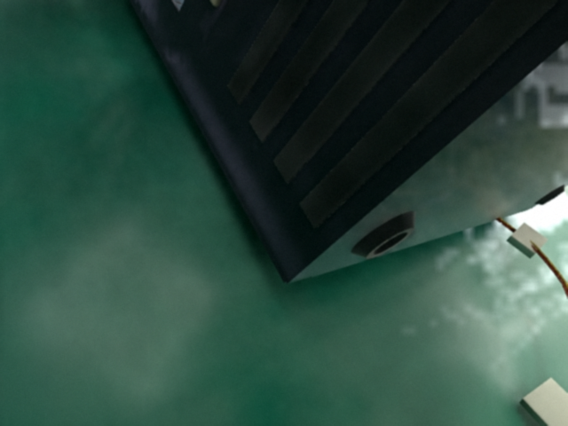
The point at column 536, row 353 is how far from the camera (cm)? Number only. 26.7
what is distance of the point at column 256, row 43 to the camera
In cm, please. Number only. 15.2
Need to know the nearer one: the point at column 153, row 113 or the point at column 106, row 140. point at column 106, row 140
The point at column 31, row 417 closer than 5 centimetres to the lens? nope
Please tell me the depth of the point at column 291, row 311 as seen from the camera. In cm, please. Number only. 16.4
